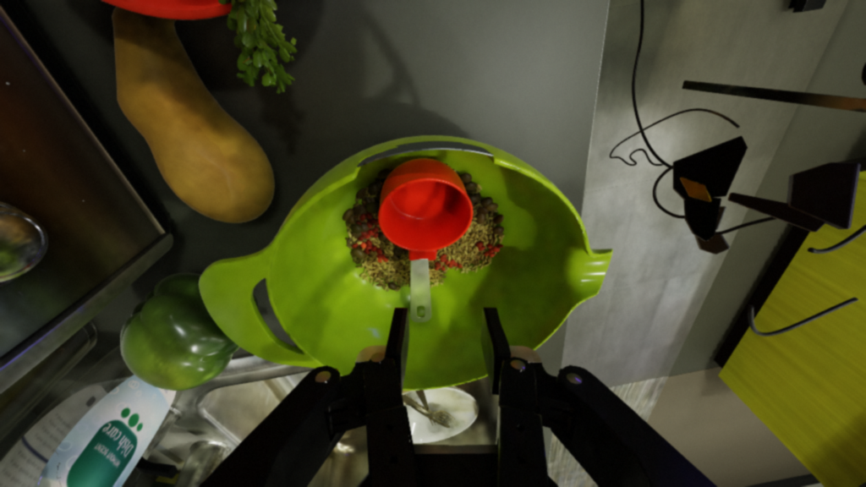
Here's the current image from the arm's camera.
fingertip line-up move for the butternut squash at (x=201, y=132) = 12.8 centimeters to the left and 9.0 centimeters up.
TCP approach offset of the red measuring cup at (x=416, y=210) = 9.0 centimeters.
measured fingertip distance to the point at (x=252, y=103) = 18.2 centimeters.
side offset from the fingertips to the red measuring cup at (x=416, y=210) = 1.9 centimeters to the left.
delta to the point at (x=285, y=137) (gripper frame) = 10.7 centimeters to the left, 8.4 centimeters up and 8.9 centimeters forward.
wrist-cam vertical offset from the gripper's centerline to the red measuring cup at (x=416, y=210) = 3.2 centimeters up.
